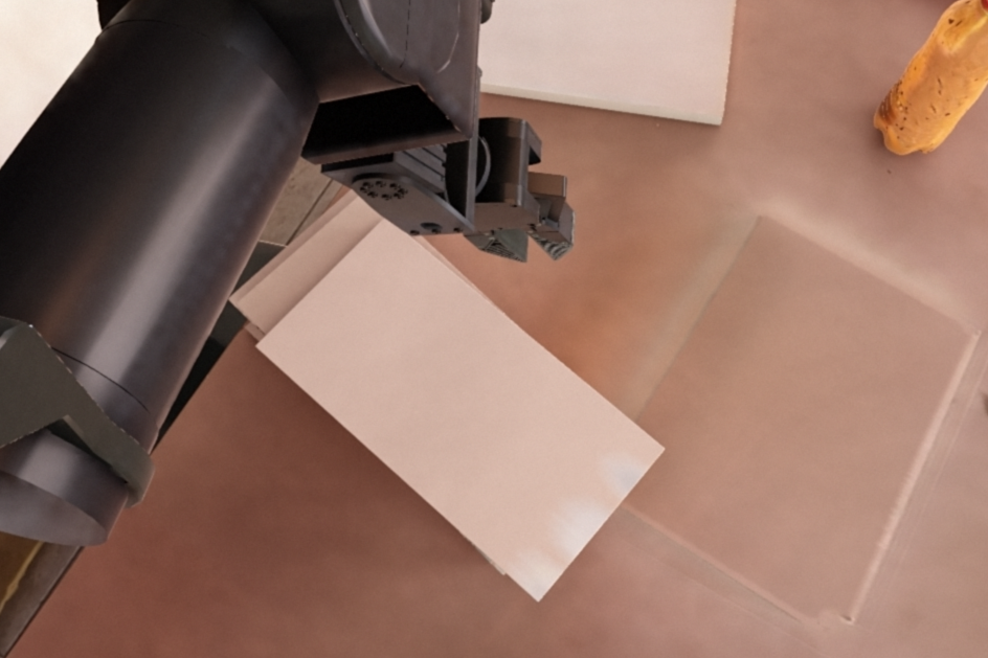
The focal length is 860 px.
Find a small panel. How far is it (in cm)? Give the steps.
Position in the image: (531, 451)
Endpoints: (315, 286), (601, 525)
Size in pixels = √((601 - 315)² + (525 - 286)²) = 373 px
Real size ≈ 29.6 cm
Depth = focal length × real size / size in pixels = 860 × 29.6 / 373 = 68.2 cm
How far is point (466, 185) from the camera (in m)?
0.475
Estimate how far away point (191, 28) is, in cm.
28.4
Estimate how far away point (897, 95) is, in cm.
77.0
